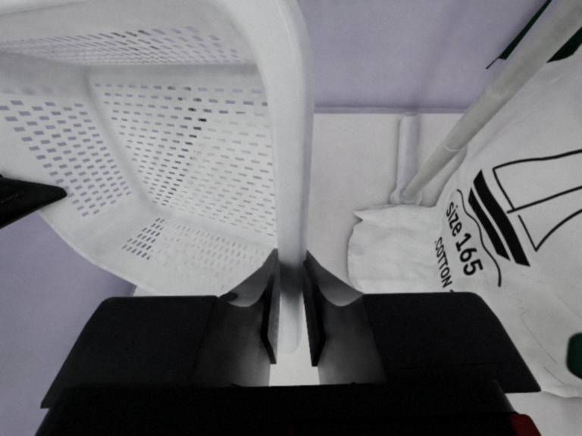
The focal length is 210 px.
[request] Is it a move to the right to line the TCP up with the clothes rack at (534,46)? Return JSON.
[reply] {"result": true}
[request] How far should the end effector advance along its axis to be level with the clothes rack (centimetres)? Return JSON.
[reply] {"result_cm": 8.4}
